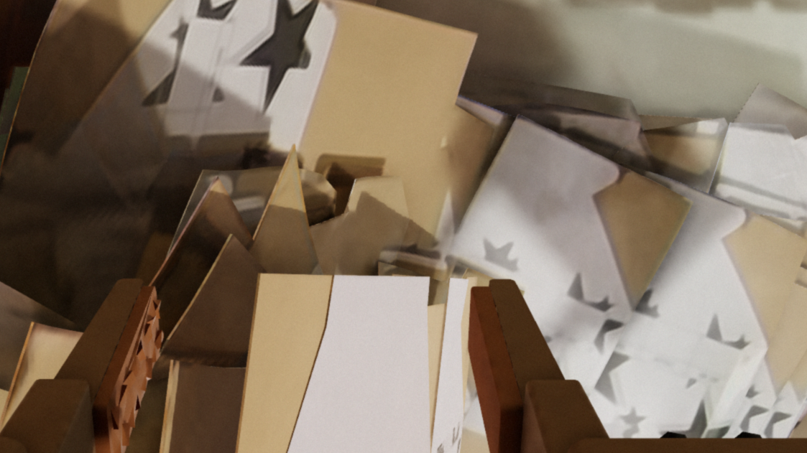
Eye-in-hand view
Identify whether pixel column 95, row 141 is left or right of the gripper in the image.
(a) right
(b) left
Answer: b
How far is it, along the gripper's heading, from the fingertips to pixel column 95, row 141?
(a) 4 inches
(b) 7 inches
(c) 12 inches
(d) 2 inches
Answer: b
If I want the fingers aimed exactly at pixel column 402, row 329, how do I shift them without going forward?
(a) 1 inch to the right / 4 inches down
(b) 1 inch to the left / 4 inches down
(c) 1 inch to the right / 4 inches up
(d) 1 inch to the left / 4 inches up
Answer: a
How far does the TCP still need to travel forward to reach the level of pixel column 347, row 81?
(a) 9 inches
(b) 13 inches
Answer: b
What's the approach-axis offset to pixel column 402, row 329 from the fingertips?
(a) 6 inches
(b) 3 inches
Answer: a
